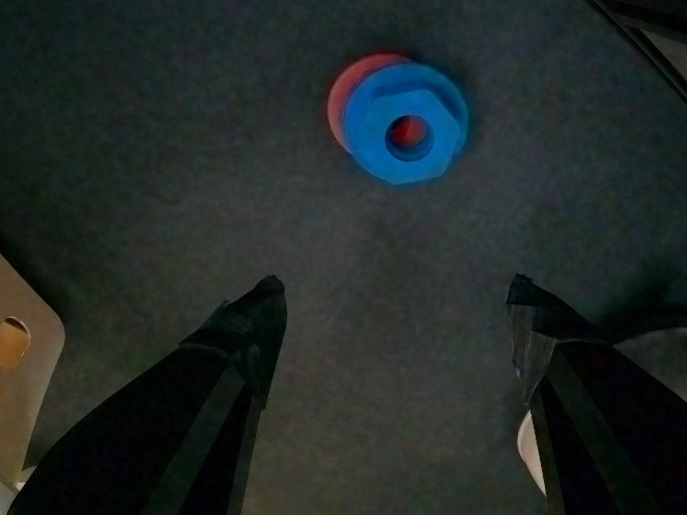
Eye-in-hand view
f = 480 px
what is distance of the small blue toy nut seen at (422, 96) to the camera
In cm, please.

Estimated at 11.0 cm.

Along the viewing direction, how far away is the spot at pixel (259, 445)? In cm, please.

Depth: 25.9 cm.

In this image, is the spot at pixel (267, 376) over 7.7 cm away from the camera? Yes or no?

yes

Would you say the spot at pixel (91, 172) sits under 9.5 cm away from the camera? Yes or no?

no

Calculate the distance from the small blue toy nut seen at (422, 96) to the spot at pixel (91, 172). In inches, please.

Looks like 5.2 in.

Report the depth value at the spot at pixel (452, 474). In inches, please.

10.7 in from the camera.

